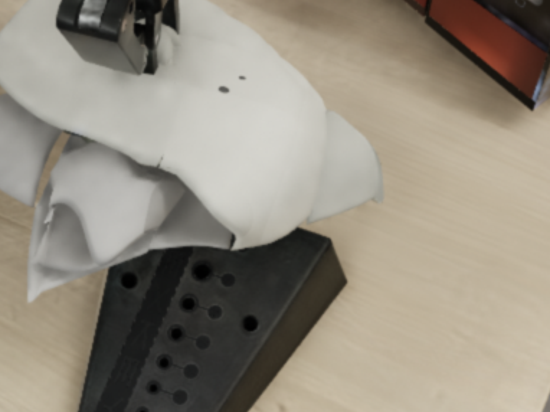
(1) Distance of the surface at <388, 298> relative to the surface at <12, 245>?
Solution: 239 mm
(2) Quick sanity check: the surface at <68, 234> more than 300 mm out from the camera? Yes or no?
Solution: yes
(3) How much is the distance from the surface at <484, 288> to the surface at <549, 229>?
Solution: 63 mm
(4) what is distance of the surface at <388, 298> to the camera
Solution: 712 mm
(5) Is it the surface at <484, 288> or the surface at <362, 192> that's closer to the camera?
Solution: the surface at <362, 192>
